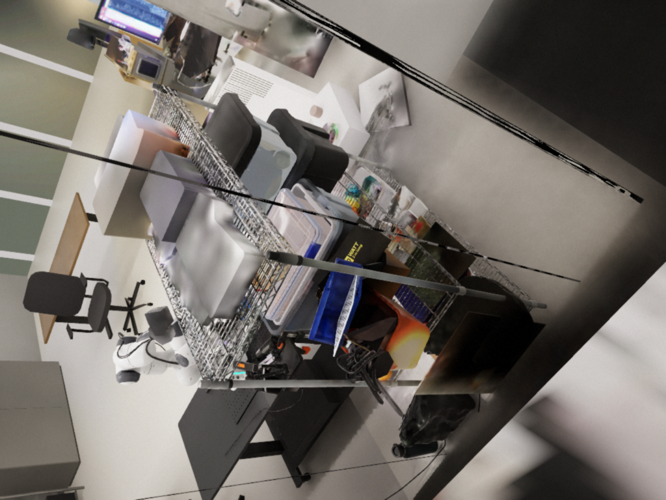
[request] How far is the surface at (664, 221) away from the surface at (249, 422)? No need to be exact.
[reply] Estimated: 219 cm.
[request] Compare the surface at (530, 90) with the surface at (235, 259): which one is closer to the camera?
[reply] It's the surface at (235, 259).
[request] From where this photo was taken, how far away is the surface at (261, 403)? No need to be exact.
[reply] Estimated at 285 cm.
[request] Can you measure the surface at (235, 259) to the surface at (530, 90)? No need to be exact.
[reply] Straight line: 193 cm.
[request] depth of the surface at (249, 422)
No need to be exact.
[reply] About 290 cm.
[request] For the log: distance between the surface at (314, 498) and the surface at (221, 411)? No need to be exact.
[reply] Straight line: 92 cm.
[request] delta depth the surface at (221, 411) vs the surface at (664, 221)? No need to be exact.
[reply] Depth difference is 94 cm.
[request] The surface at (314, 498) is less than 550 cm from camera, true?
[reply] yes
